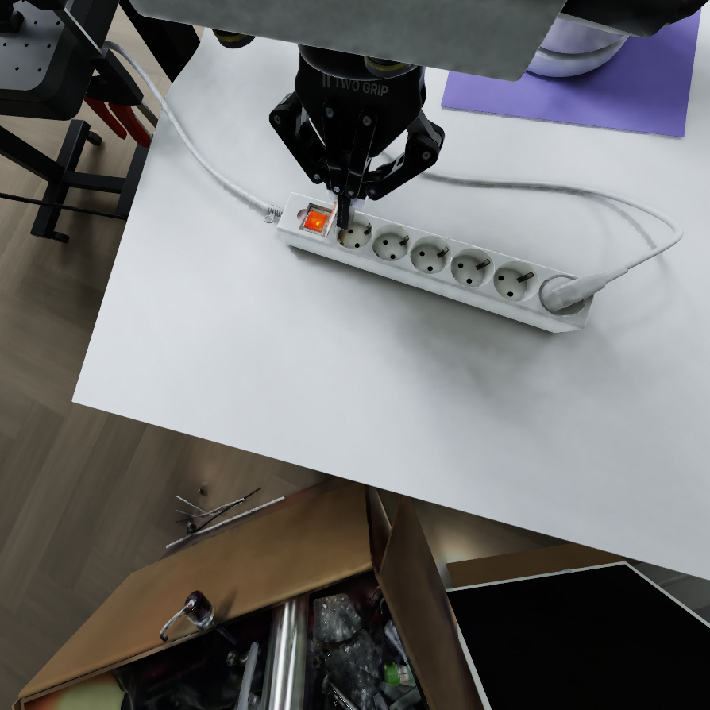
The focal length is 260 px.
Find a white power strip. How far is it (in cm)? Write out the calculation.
Location: (312, 233)
Edges: (268, 212), (590, 311)
Span in the image = sqrt((590 - 268)**2 + (311 - 212)**2) = 337 px
Real span ~ 34.8 cm
Distance from the camera = focal length * real span / span in the image = 260 * 34.8 / 337 = 26.8 cm
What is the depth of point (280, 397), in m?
0.308
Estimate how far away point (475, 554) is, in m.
0.876
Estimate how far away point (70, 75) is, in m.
0.304
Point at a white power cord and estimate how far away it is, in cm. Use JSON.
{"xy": [655, 214], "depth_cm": 25.8}
